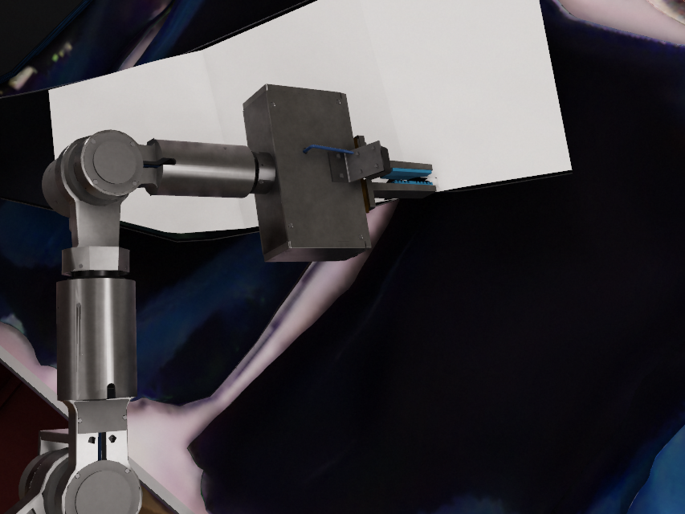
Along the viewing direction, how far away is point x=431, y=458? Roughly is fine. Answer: 93 cm.
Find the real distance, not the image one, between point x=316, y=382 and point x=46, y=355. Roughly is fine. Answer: 31 cm.
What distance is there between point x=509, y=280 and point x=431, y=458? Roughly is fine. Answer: 20 cm.
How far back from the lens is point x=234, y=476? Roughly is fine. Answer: 95 cm.
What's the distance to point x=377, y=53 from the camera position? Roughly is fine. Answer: 90 cm.
